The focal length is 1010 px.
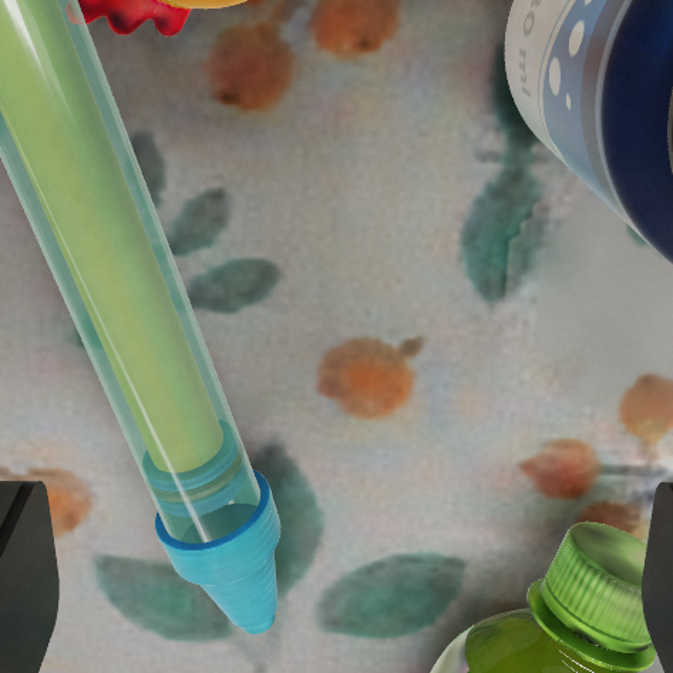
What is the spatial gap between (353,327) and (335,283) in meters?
0.014

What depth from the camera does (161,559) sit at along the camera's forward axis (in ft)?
1.001

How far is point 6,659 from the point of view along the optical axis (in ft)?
0.372

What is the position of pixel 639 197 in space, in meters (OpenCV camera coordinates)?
(0.045, -0.021, 0.150)

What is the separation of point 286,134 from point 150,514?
11.9 centimetres

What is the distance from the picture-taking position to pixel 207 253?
0.889 ft

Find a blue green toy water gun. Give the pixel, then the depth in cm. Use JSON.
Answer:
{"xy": [4, 46], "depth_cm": 18.6}

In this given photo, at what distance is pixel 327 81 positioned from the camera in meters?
0.254

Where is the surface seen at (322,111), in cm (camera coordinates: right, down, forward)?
(-0.4, -5.8, 25.7)

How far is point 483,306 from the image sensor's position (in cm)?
27.5

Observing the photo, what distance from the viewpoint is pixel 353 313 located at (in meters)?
0.277

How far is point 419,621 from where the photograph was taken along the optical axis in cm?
31.2

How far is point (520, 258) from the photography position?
0.887 ft
